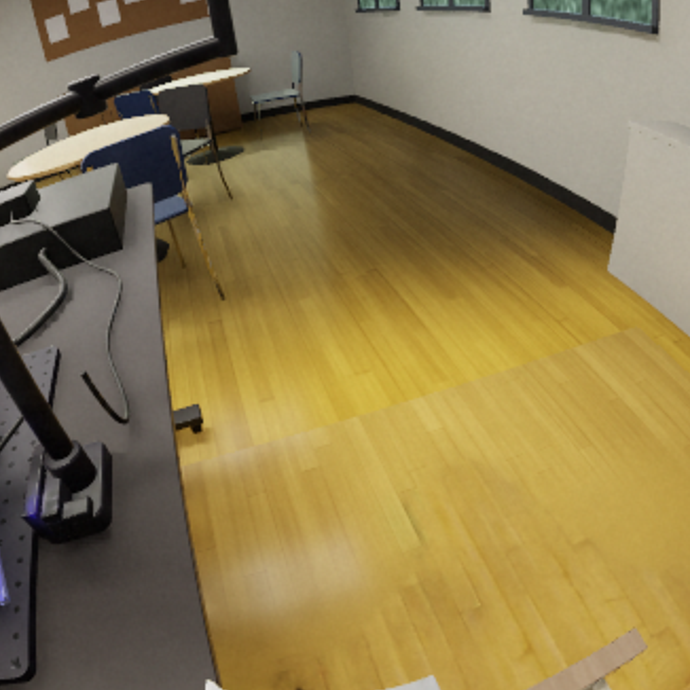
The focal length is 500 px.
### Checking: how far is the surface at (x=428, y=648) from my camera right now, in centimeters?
Looks like 97.5 centimeters.

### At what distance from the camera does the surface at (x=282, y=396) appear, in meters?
1.669 meters, roughly.

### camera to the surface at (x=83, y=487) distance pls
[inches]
Around 15.6 inches.

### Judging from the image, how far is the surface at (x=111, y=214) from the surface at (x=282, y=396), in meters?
It's about 0.977 meters.

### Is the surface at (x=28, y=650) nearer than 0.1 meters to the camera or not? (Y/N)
N

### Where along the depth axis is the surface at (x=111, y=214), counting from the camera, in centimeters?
About 80.8 centimeters.

